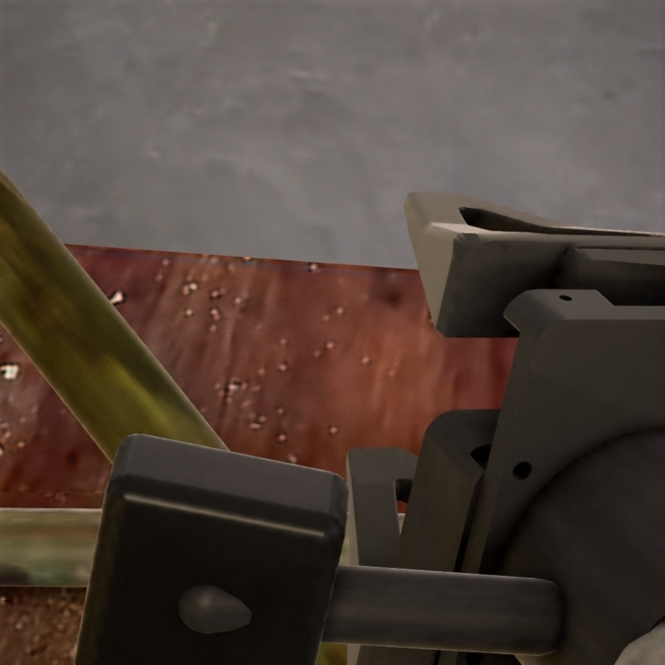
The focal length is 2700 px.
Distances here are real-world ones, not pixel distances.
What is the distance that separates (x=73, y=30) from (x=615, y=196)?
0.492 m

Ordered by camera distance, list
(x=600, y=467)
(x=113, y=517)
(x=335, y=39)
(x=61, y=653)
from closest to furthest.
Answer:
(x=113, y=517), (x=600, y=467), (x=61, y=653), (x=335, y=39)

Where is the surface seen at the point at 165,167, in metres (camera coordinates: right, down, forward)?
(-0.132, -0.130, 2.136)

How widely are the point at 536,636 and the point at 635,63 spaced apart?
1771mm

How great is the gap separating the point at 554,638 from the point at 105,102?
1.745m

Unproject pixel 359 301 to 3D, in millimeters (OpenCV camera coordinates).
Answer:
(10, -12, 1021)

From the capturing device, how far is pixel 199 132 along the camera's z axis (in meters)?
2.166

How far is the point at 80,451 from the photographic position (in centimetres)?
96.9

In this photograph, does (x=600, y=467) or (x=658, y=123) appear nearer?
(x=600, y=467)

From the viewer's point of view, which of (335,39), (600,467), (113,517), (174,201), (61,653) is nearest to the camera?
(113,517)

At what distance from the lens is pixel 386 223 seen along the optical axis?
208.3 centimetres

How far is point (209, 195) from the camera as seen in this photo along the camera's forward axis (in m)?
2.111

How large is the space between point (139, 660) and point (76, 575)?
0.436 meters

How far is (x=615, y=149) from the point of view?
2141mm

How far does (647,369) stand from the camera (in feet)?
1.633

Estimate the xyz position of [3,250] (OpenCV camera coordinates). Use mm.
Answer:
(-88, -22, 718)

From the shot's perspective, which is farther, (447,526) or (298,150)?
(298,150)

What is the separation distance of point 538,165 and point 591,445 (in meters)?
1.639

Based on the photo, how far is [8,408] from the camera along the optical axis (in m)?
0.984

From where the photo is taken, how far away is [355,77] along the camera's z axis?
7.259ft

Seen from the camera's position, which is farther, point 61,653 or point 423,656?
point 61,653

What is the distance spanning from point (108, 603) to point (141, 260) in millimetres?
578

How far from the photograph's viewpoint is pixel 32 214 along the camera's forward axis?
2.386 ft
